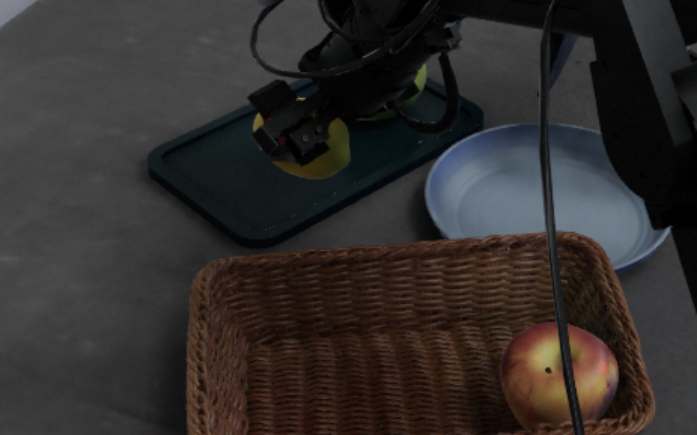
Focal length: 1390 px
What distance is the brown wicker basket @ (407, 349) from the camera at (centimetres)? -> 97.5 cm
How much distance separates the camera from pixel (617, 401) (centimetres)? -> 89.1 cm
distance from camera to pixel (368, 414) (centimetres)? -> 93.1 cm
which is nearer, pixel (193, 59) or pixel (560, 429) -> pixel (560, 429)
